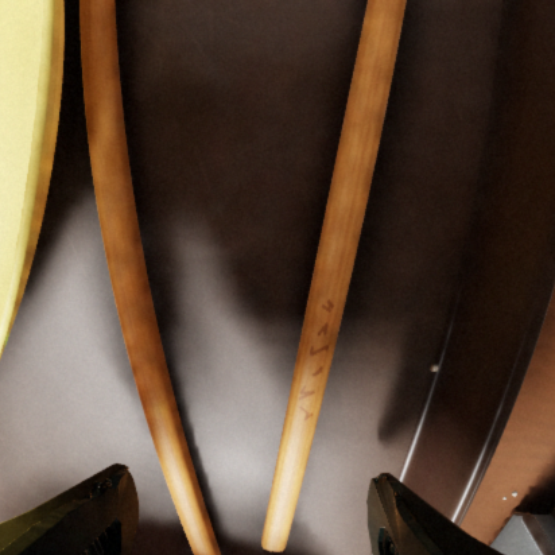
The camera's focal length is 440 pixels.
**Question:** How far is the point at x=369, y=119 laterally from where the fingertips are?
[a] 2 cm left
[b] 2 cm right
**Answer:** [b] 2 cm right

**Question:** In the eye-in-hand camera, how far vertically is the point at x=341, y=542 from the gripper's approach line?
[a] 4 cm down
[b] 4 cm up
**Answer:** [a] 4 cm down

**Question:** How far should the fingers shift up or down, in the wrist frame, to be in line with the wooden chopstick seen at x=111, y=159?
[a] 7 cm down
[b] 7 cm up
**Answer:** [b] 7 cm up

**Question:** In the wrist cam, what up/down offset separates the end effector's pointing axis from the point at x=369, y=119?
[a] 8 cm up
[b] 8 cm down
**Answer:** [a] 8 cm up

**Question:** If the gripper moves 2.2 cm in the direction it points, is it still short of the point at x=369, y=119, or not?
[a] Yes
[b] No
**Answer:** [b] No

